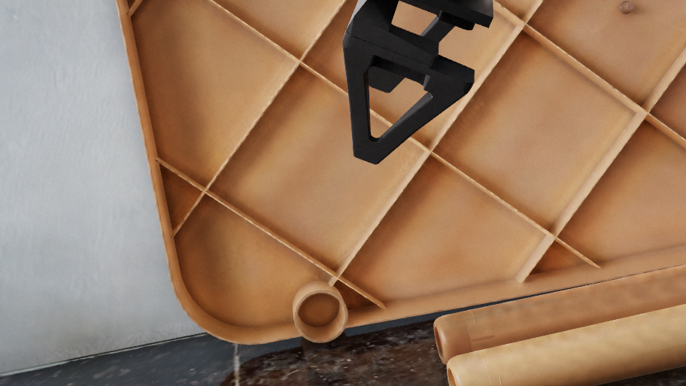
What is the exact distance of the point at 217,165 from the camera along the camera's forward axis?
2.223 feet

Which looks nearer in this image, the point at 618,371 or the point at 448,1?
the point at 448,1

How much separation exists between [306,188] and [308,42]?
0.120 meters

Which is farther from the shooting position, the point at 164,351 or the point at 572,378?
the point at 164,351

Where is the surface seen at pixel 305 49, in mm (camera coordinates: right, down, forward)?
(-31, -118, 675)

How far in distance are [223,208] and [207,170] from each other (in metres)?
0.034

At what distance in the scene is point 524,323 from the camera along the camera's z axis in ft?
1.916

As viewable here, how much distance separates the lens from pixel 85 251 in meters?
0.714

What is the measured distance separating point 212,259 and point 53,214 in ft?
0.476

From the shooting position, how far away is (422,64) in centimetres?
39.9

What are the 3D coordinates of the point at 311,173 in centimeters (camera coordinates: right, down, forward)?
(-2.7, -1.6, 68.7)

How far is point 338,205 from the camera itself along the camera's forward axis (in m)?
0.692

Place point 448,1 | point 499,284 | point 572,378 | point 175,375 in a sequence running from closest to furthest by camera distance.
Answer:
point 448,1, point 572,378, point 175,375, point 499,284

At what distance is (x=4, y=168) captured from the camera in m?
0.692

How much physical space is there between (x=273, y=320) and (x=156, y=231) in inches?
5.09

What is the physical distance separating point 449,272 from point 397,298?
0.050 m

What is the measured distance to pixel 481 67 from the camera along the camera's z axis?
0.693m

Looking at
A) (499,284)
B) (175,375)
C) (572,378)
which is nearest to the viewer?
(572,378)

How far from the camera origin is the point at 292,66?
0.676 metres

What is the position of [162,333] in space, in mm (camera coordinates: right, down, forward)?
(-161, 126, 738)

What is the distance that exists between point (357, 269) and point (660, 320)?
0.256m

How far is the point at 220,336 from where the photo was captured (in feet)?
2.160
